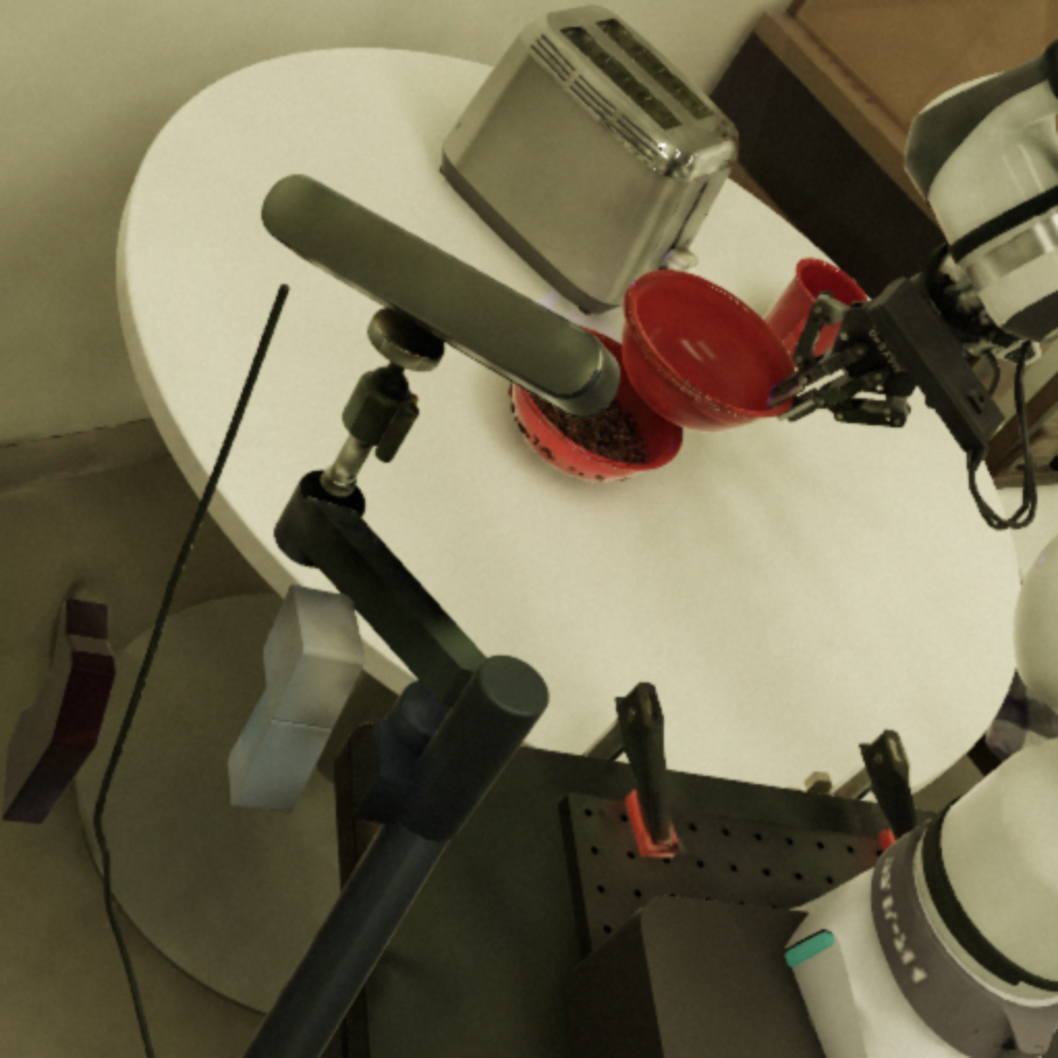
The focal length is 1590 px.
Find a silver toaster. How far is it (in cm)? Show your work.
Position in the image: (625, 196)
Opposite edges: (494, 66), (689, 246)
Apparent size = √((689 - 494)² + (246 - 66)²) = 265 px
True size ≈ 24.5 cm
Distance from the camera = focal length × true size / apparent size = 1590 × 24.5 / 265 = 147.0 cm
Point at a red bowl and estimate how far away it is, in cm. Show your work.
Position in the image: (714, 320)
Opposite edges: (653, 271), (773, 416)
Apparent size = √((773 - 653)² + (416 - 271)²) = 188 px
True size ≈ 16.3 cm
Distance from the camera = focal length × true size / apparent size = 1590 × 16.3 / 188 = 137.9 cm
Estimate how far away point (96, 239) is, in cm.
170.2
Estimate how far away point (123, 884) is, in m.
1.697
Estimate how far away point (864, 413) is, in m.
1.285
